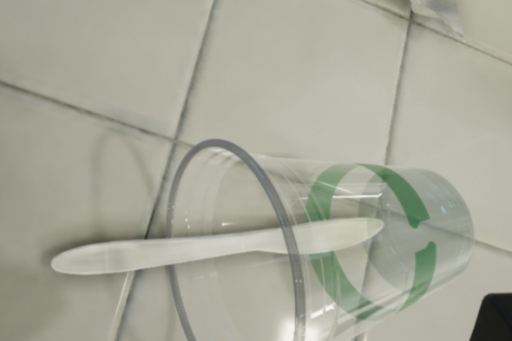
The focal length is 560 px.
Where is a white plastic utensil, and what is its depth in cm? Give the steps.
Location: (160, 249)
Endpoints: (167, 238), (170, 264)
Size in the image = √((170 - 167)² + (264 - 238)²) = 26 px
Physical size ≈ 1.1 cm
Depth = focal length · physical size / size in the image = 560 · 1.1 / 26 = 23.7 cm
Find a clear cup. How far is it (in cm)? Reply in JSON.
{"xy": [288, 303], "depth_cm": 24.8}
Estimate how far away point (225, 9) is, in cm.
28.4
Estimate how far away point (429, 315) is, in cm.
28.2
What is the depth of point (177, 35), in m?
0.273
